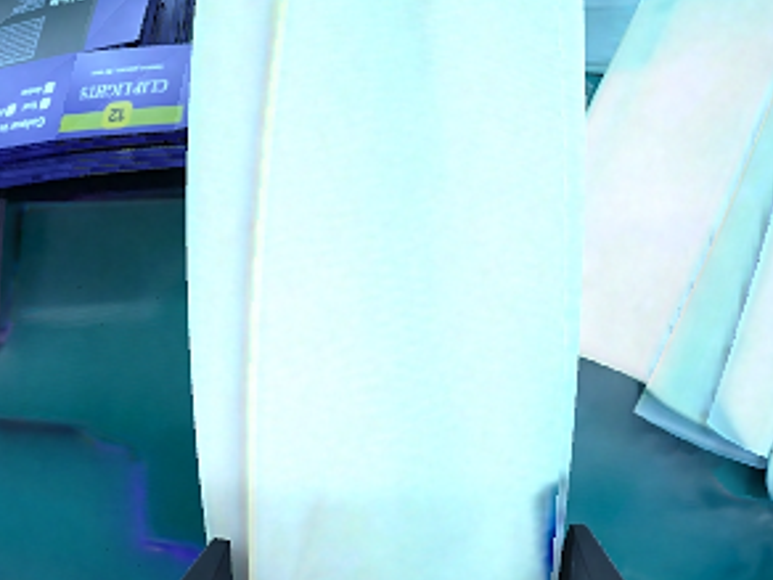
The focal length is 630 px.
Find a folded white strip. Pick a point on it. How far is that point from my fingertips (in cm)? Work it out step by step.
Where the fingertips would meet: at (401, 546), depth ≈ 11.4 cm
Folded white strip: at (377, 290), depth ≈ 9.8 cm
Forward = object depth - fingertip depth = 9.8 - 11.4 = -1.6 cm
Right of the fingertips ≈ -0.3 cm
Down from the fingertips ≈ -4.7 cm
Straight-line distance = √(forward² + right² + down²) = √((-1.6)² + (-0.3)² + (-4.7)²) = 5.0 cm
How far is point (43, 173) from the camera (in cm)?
19.1
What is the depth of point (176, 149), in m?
0.188
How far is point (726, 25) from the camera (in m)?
0.217
